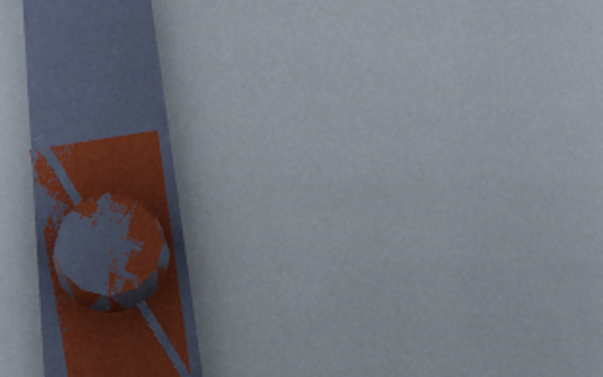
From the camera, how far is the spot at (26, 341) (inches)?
About 2.9 in.
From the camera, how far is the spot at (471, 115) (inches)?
About 3.1 in.
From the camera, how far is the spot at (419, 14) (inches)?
About 3.1 in.
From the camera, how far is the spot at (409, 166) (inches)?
About 3.0 in.
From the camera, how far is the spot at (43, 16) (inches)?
About 3.0 in.
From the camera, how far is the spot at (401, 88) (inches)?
About 3.1 in.
